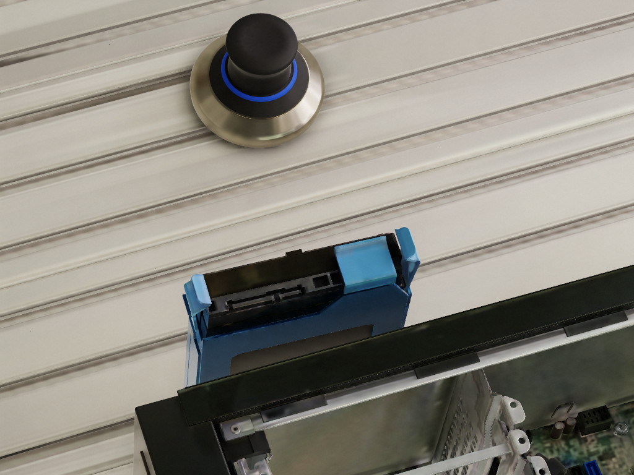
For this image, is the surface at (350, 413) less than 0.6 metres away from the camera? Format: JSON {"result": false}
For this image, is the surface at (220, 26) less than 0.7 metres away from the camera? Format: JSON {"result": false}
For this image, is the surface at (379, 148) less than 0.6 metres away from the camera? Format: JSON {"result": false}
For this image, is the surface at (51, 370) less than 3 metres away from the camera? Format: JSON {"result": true}
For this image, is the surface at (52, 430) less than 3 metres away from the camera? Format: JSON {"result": true}
